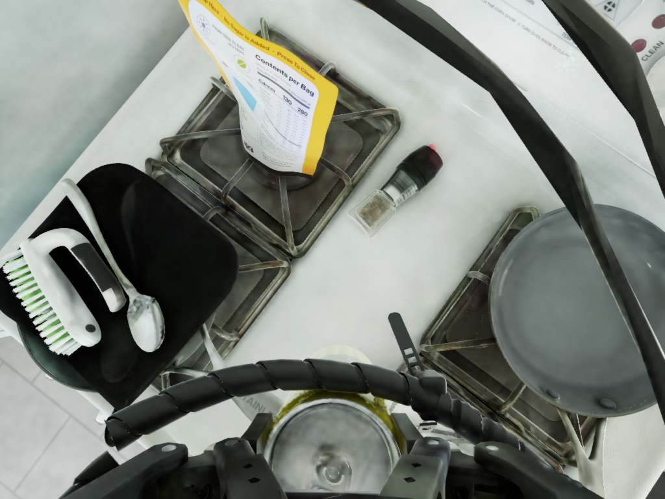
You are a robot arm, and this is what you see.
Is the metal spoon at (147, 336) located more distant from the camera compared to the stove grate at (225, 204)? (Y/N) N
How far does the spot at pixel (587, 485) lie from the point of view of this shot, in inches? about 13.8 in
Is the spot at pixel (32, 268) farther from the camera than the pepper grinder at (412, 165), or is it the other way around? the pepper grinder at (412, 165)
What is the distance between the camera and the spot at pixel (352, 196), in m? about 0.485 m
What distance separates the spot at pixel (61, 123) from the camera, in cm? about 47.7 cm
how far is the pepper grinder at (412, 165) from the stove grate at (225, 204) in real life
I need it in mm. about 226 mm
